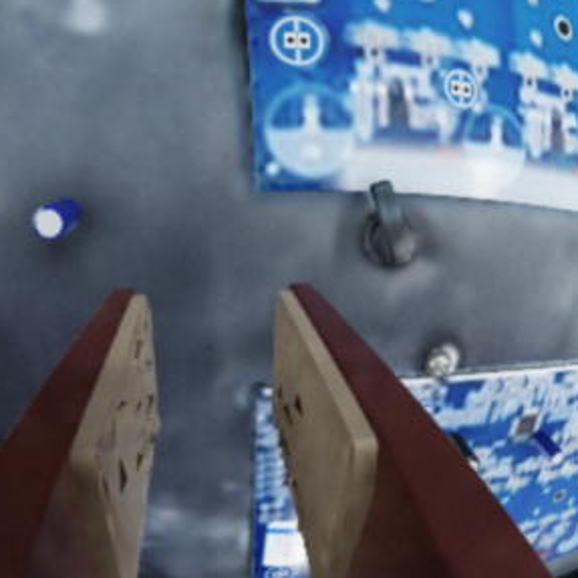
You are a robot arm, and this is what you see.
Relative to the camera, the surface at <403, 293> sits at a depth of 4 inches.
Of the surface at <548, 387> and the surface at <135, 113>, the camera is farther from the surface at <548, 387>.
The surface at <21, 385> has a depth from the camera of 3 inches.
In the real scene, the surface at <548, 387> and the surface at <21, 385> are separated by 5 inches, point to point.
Measured from the camera, the surface at <103, 186> is 3 inches away.
The surface at <150, 240> lies at roughly 3 inches from the camera.
